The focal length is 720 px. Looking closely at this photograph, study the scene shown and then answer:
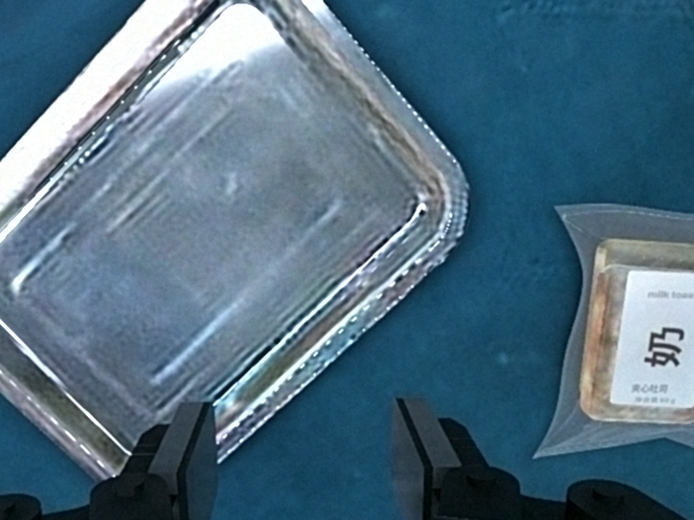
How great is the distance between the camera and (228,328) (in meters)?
0.394

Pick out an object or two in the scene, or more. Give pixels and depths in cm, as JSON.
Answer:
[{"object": "silver tray", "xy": [231, 276], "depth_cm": 39.1}, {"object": "bagged bread", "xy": [664, 384], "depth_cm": 37.3}]

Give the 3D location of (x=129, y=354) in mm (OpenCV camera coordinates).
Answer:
(-123, 53, 393)

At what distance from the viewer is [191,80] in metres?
0.376

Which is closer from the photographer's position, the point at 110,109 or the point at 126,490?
the point at 126,490

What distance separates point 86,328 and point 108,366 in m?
0.024

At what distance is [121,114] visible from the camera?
1.231 feet

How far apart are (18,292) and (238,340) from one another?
0.123 metres

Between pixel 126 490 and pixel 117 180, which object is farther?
pixel 117 180

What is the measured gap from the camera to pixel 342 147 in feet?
1.263

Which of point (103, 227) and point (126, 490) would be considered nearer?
point (126, 490)

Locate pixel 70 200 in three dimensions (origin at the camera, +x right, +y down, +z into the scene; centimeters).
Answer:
(-14.8, -3.1, 38.0)

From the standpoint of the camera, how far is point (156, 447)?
0.136 metres

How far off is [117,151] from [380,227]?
144mm

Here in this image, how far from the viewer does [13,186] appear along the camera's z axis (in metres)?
0.363

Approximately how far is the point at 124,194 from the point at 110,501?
297 millimetres

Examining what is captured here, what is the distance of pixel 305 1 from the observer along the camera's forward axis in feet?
1.174

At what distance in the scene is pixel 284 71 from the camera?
0.378 metres
